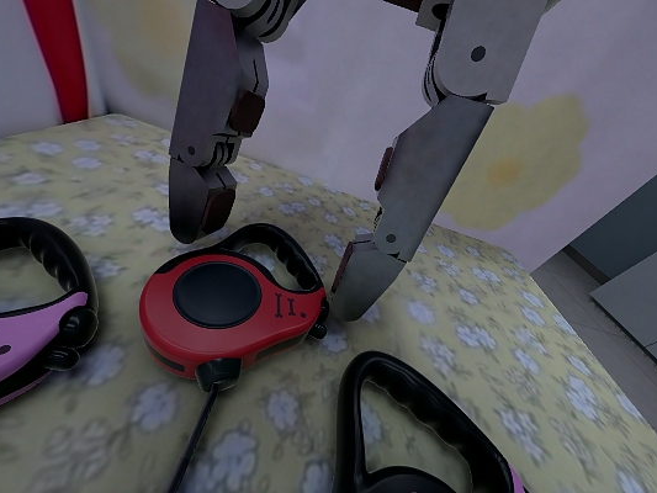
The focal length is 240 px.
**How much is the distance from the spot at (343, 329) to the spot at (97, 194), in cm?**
23.5 centimetres

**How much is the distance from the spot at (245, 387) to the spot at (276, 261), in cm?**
10.0 centimetres

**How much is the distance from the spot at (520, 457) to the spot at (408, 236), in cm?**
15.1 centimetres

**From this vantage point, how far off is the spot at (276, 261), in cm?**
20.3 centimetres

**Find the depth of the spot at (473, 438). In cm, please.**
12.6 centimetres

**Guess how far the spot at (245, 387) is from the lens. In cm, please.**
12.6 centimetres

